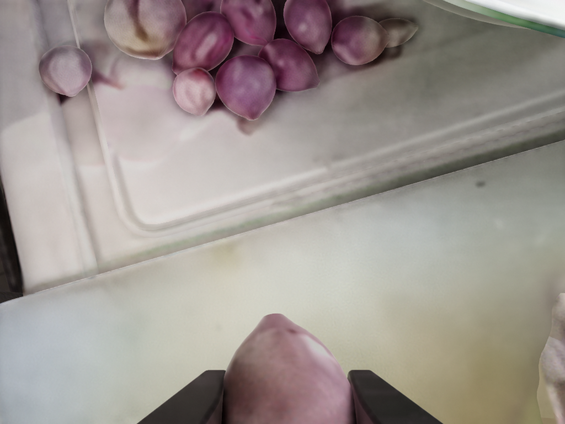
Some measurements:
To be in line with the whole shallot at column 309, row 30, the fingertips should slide 0.013 meters to the right.
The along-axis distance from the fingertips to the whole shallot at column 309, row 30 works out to 0.159 meters.
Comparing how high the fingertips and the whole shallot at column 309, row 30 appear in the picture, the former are lower.
